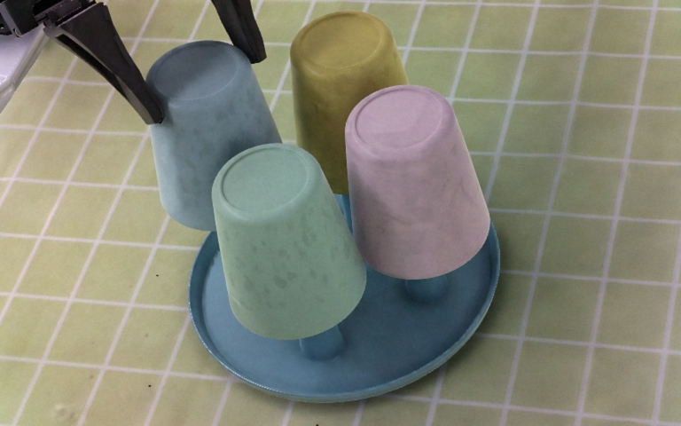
Is it the pink cup at (412, 135) or the spot at pixel (42, 98) that's farther from the camera?
a. the spot at pixel (42, 98)
b. the pink cup at (412, 135)
a. the spot at pixel (42, 98)

How far off is the spot at pixel (488, 343) from whoever took this picture?
a. 134 centimetres
b. 89 centimetres
b. 89 centimetres

Can you measure the spot at pixel (569, 15) to the green cup at (293, 260)?
a. 13 centimetres
b. 21 centimetres
c. 35 centimetres
c. 35 centimetres

